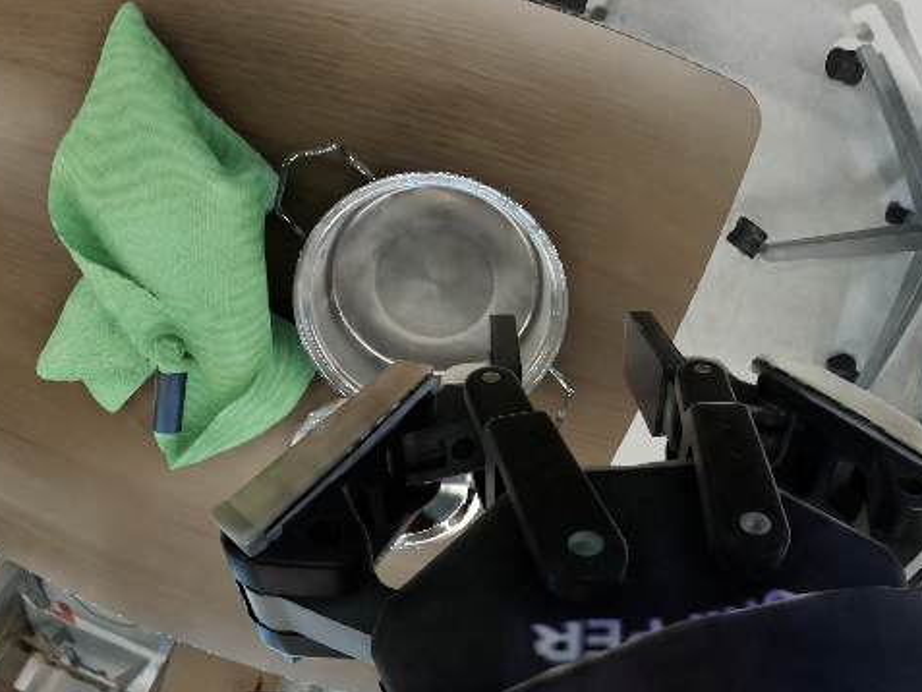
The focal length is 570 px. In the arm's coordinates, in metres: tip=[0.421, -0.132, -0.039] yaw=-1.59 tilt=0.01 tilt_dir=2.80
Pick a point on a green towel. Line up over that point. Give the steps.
Green towel: pixel (190, 312)
Where the gripper would land: (555, 301)
Offset right in the image ≈ -0.132 m
Offset up in the image ≈ 0.003 m
Image right, in the arm's axes = (cos(yaw), sin(yaw)) = (cos(-1.59), sin(-1.59)) = (-0.019, -1.000)
Image up, in the arm's axes = (-sin(yaw), cos(yaw)) = (1.000, -0.019)
Move = offset right × image right + offset up × image up = -0.132 × (-0.019, -1.000) + 0.003 × (1.000, -0.019) = (0.006, 0.132) m
New position = tip + move = (0.421, -0.132) + (0.006, 0.132) = (0.427, 0.000) m
Length of the move = √(0.006² + 0.132²) = 0.132 m
Lined up before the move (within 0.02 m)? 0.132 ≥ 0.02, so no
